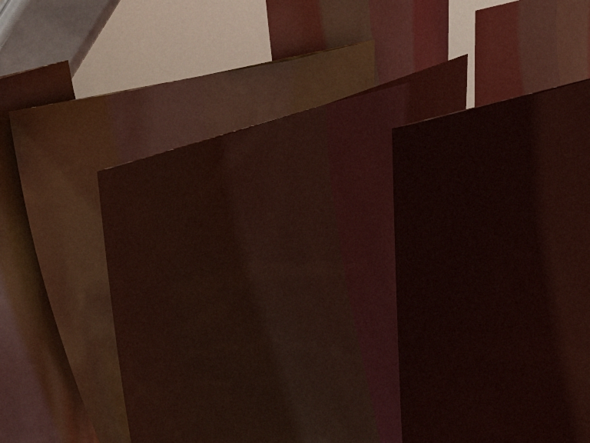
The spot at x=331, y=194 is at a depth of 20.9 centimetres.
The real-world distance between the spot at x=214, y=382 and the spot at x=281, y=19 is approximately 17.9 centimetres.
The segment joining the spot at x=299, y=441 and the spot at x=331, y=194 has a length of 5.8 centimetres.
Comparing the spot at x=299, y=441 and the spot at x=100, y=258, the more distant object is the spot at x=100, y=258.
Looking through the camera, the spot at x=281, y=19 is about 32.7 centimetres away.
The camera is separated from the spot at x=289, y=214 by 19.8 centimetres.
